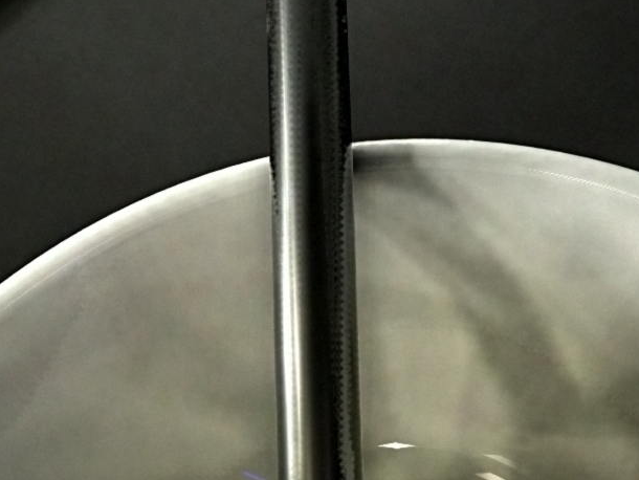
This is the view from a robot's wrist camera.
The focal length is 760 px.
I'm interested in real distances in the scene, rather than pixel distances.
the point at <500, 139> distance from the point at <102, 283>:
10.3 cm
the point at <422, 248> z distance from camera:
10.0 cm
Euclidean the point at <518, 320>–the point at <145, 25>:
14.0 cm
